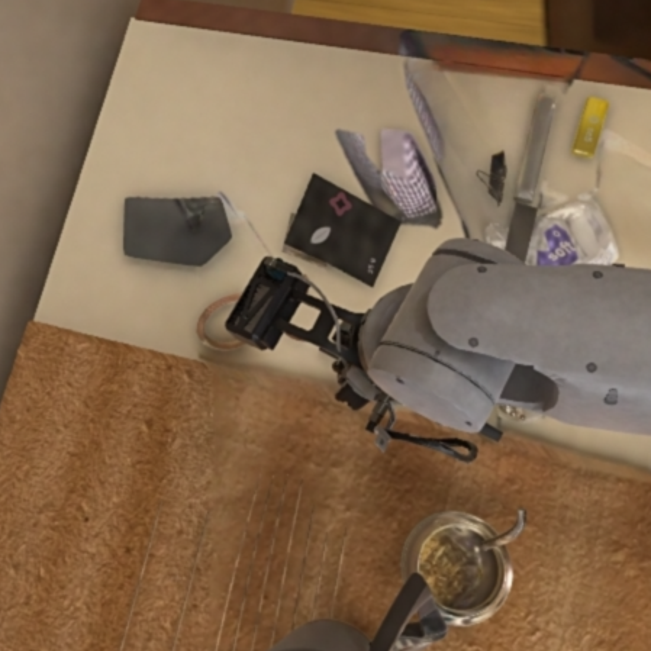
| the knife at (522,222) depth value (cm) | 77.0 |
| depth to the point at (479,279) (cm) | 45.5 |
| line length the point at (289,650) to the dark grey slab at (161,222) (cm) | 45.0 |
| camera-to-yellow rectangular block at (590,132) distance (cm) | 78.6 |
